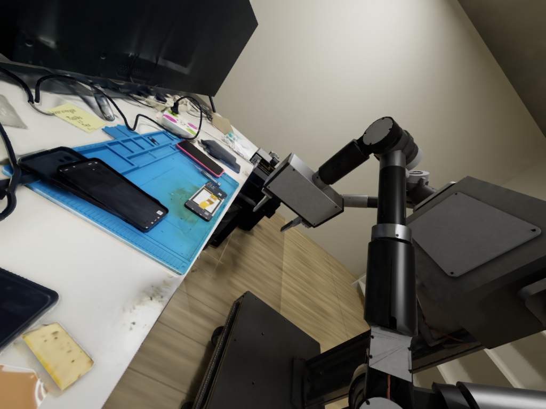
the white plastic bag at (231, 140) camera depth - 985 millimetres
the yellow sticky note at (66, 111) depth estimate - 428 millimetres
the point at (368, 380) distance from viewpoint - 202 millimetres
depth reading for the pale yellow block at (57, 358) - 194 millimetres
